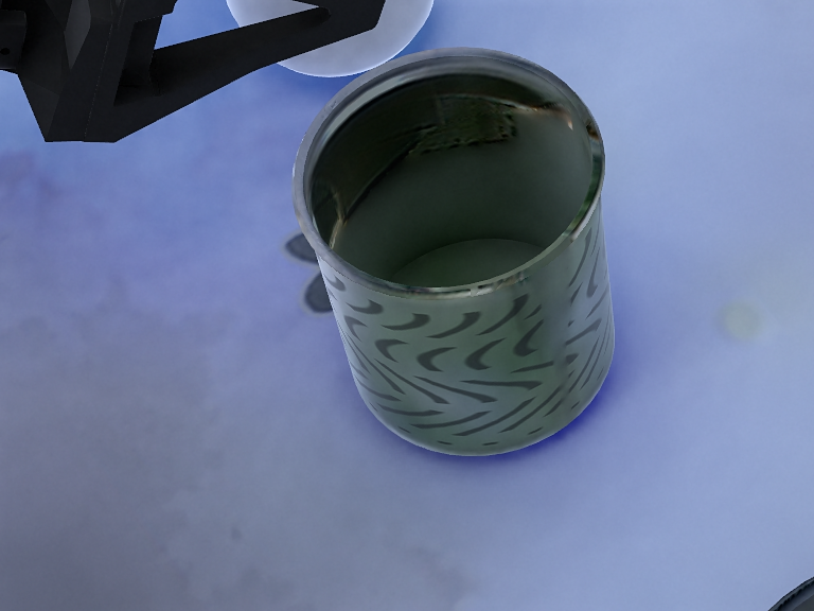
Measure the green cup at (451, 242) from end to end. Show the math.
Physical span: about 10.3 cm
Opposite edges: (441, 47), (463, 456)
Span in pixels = sqrt((463 - 441)^2 + (456 - 47)^2) = 410 px
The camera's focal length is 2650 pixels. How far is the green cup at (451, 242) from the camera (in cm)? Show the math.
Depth = focal length * physical span / span in pixels = 2650 * 10.3 / 410 = 66.6 cm
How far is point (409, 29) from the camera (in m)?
0.744
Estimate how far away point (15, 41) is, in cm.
65.8
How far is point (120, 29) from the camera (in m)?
0.630
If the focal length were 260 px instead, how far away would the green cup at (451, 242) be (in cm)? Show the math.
Depth = focal length * physical span / span in pixels = 260 * 10.3 / 410 = 6.5 cm
